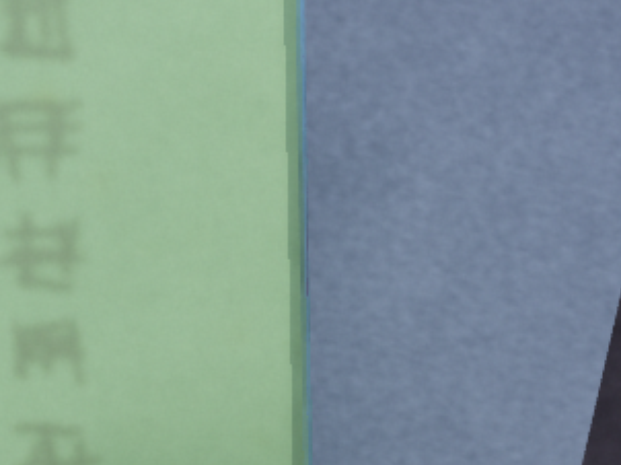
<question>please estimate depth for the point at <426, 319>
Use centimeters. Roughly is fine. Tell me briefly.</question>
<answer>The camera is separated from the point at <426, 319> by 28 centimeters.</answer>
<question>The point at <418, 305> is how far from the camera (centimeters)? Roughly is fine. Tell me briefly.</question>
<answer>Relative to the camera, the point at <418, 305> sits at a depth of 28 centimeters.</answer>
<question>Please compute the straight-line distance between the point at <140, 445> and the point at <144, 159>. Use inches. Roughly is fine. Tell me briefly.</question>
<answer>Straight-line distance, the point at <140, 445> to the point at <144, 159>: 1 inch.</answer>
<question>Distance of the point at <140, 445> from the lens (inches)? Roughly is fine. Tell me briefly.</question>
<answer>The range from the camera to the point at <140, 445> is 5 inches.</answer>
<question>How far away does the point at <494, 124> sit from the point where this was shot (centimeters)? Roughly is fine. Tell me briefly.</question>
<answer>From the lens, the point at <494, 124> is about 27 centimeters away.</answer>
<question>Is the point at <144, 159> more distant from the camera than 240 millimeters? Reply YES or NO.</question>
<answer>NO.</answer>
